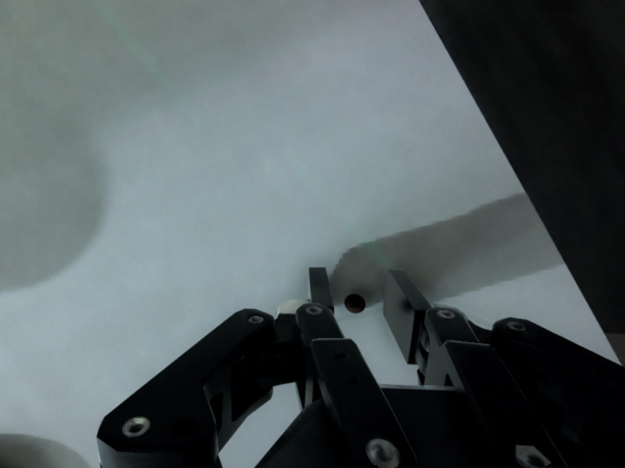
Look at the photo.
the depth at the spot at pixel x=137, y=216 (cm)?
16.8 centimeters.

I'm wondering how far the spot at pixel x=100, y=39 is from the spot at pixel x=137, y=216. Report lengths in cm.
8.0 centimeters.

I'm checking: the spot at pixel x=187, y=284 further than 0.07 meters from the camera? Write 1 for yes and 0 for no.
1

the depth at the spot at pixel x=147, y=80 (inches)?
6.5 inches.

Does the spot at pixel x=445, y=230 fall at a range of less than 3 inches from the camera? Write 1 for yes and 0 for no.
0

